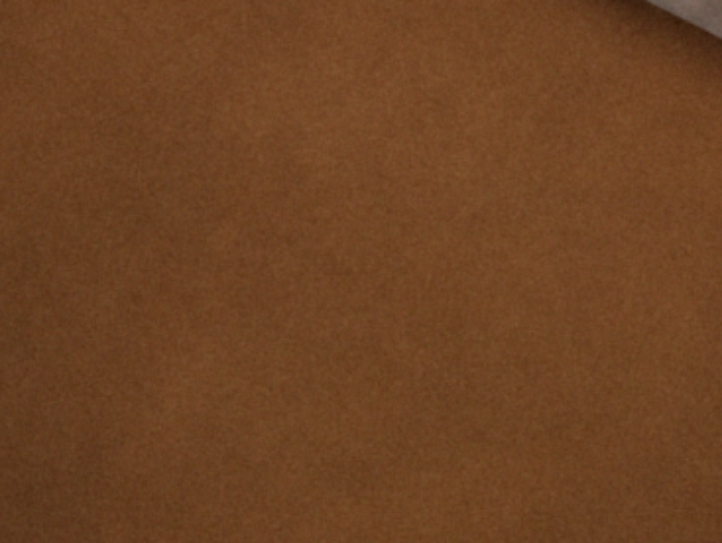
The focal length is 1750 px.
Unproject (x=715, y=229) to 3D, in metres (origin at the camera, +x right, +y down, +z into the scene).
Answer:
(0.022, -0.003, 0.108)

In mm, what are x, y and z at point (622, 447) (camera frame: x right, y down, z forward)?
(15, 10, 103)

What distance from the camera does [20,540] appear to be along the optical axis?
0.099 metres

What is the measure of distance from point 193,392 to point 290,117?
19mm

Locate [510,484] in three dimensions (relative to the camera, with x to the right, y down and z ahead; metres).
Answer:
(0.009, 0.012, 0.102)

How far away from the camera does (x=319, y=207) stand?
0.108 meters

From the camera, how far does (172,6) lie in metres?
0.112

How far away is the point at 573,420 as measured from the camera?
0.104 m

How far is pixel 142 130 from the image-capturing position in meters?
0.109

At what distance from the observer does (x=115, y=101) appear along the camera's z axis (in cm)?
10.9

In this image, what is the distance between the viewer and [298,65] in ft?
0.364

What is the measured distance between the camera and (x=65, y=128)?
0.109 m

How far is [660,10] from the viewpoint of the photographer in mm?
113

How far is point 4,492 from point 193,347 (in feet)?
0.046
